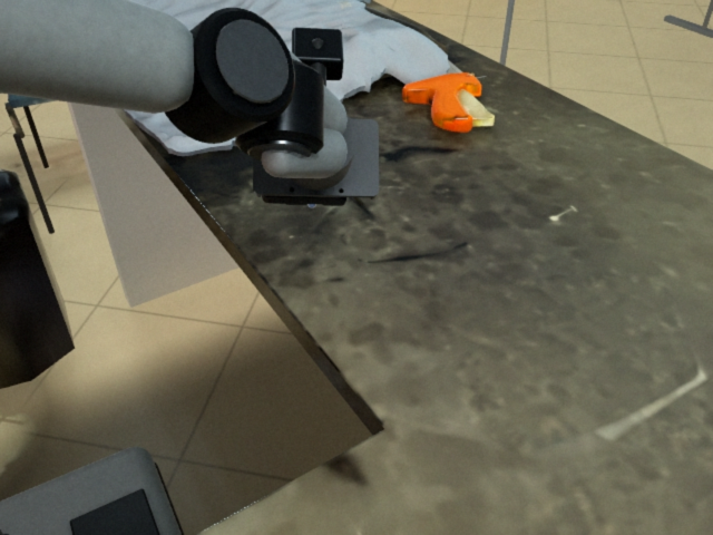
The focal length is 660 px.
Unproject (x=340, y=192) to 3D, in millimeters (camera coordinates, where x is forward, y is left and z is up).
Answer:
(555, 14, 63)

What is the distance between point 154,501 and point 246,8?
97.7 cm

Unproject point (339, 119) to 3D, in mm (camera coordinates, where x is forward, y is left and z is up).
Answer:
(476, 12, 106)

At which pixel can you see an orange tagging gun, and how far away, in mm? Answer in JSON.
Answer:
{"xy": [448, 88], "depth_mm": 879}

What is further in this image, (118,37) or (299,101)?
(299,101)

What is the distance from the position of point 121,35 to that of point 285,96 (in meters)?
0.095

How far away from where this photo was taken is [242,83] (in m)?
0.356

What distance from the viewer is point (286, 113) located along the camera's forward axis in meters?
0.411

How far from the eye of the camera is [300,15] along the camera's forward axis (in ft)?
3.425

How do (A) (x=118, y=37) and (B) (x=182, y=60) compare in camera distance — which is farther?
(B) (x=182, y=60)

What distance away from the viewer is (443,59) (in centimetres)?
93.6

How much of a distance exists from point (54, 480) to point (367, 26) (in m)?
1.125

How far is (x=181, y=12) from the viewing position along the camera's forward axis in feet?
3.664

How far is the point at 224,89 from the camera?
35.3cm

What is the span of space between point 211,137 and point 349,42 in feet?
1.946

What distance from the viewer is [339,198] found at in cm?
55.4

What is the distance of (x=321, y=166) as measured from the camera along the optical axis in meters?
0.460

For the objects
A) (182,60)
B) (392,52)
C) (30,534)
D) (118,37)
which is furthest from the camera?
(30,534)
